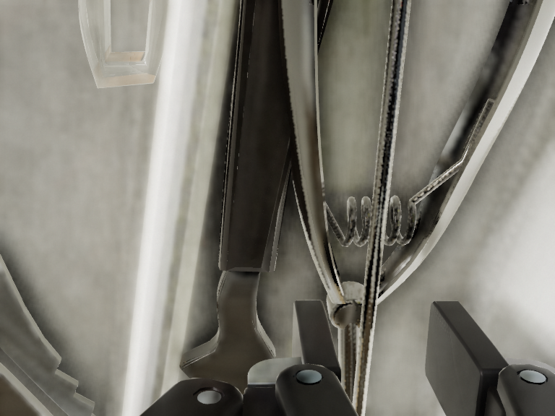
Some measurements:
Seen from the camera, of the spot at pixel (526, 45) and the spot at pixel (543, 323) the further one is the spot at pixel (543, 323).
As the crow flies, the spot at pixel (73, 138) to the spot at pixel (543, 323) is 0.125 m.
The spot at pixel (38, 29) sits 0.148 m from the camera.
From where the picture was taken, the spot at pixel (73, 138) is about 0.161 m away.
Looking at the spot at pixel (418, 323) and the spot at pixel (199, 37), the one further back is the spot at pixel (418, 323).
The distance of the spot at pixel (38, 29) from the spot at pixel (408, 95) is about 0.088 m.
